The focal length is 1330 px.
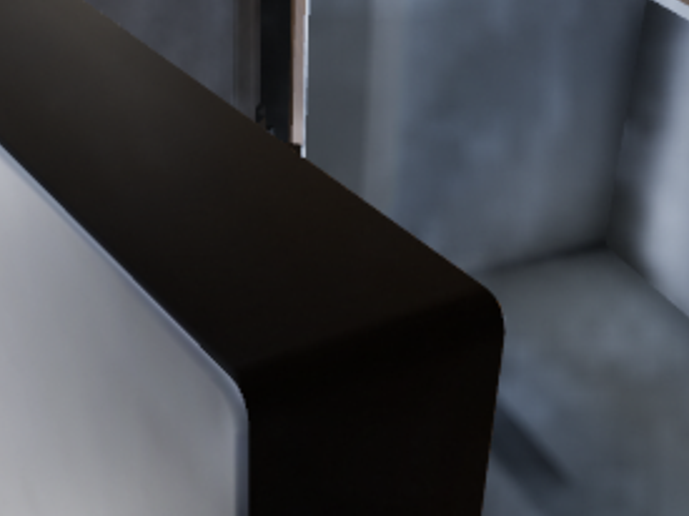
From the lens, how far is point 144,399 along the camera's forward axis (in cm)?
10.5

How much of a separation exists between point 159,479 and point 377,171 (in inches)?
7.04

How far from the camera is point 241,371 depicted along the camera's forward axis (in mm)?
90

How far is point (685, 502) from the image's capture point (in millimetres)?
242

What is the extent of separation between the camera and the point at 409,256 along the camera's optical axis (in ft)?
0.34

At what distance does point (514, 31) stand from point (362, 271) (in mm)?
184

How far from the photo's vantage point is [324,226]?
10.8 centimetres

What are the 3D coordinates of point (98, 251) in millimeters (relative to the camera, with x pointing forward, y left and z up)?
(105, 19, 1)

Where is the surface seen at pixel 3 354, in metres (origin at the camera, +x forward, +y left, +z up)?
(0.136, 0.035, -0.010)

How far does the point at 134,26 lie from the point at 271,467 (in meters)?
0.21

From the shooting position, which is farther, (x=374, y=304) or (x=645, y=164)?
(x=645, y=164)

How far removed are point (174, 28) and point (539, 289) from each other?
3.89 inches

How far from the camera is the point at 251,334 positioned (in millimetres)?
94

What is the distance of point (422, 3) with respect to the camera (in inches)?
10.42

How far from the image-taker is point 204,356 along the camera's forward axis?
9.3 cm

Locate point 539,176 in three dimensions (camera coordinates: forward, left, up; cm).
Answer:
(30.0, -4.3, 1.8)

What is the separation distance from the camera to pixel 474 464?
0.11m

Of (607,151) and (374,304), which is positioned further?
(607,151)

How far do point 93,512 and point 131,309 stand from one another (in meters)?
0.03

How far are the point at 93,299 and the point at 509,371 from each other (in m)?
0.17
